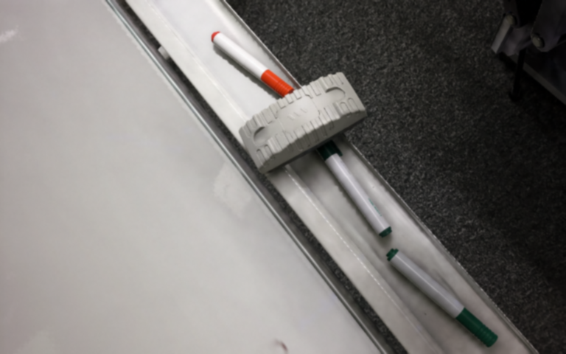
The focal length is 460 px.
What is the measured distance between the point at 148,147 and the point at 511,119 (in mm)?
1063

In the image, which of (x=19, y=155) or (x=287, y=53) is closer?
(x=19, y=155)

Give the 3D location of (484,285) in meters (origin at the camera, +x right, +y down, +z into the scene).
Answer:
(0.477, 0.257, 1.093)

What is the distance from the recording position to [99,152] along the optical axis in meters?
0.202

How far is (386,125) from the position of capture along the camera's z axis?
119.4 centimetres

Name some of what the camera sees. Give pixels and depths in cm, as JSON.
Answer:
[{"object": "grey whiteboard eraser", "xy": [301, 113], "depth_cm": 49.6}, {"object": "white marker", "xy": [353, 184], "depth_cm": 52.6}]

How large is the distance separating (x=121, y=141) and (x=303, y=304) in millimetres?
129

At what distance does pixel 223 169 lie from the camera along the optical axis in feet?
1.023

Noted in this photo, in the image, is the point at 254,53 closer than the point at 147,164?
No

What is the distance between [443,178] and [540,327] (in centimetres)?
39.9

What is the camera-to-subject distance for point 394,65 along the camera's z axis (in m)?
1.199

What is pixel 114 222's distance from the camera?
174 millimetres

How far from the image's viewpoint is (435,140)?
115.3 centimetres

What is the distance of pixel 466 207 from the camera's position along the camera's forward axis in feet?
3.670

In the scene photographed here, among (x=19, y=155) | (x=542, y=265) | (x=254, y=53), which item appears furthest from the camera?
(x=542, y=265)

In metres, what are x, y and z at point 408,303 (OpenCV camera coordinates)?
(0.140, 0.141, 0.515)

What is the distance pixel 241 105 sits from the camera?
1.960 feet

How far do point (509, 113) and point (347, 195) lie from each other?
74.9 cm
